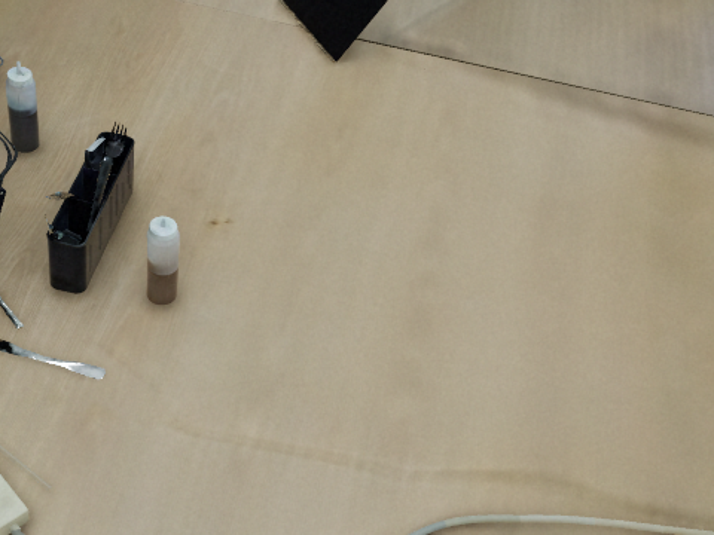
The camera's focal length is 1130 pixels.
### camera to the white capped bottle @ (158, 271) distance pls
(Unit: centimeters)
168

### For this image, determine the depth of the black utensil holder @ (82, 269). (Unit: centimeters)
169

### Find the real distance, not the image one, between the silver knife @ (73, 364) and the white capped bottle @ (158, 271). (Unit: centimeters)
18

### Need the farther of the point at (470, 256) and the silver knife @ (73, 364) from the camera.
point at (470, 256)

